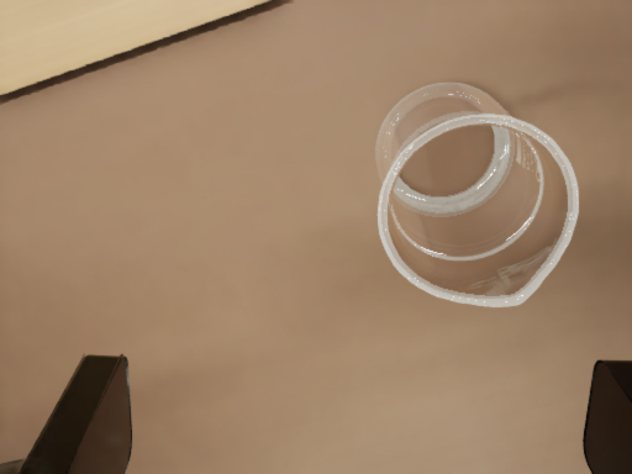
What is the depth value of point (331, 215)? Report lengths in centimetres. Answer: 23.9 cm.
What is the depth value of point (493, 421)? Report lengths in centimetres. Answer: 27.0 cm.
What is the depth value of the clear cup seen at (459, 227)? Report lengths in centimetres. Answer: 19.6 cm.
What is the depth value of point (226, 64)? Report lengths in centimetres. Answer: 22.1 cm.
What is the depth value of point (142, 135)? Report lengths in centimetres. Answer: 23.0 cm.
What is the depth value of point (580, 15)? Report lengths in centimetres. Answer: 21.3 cm.
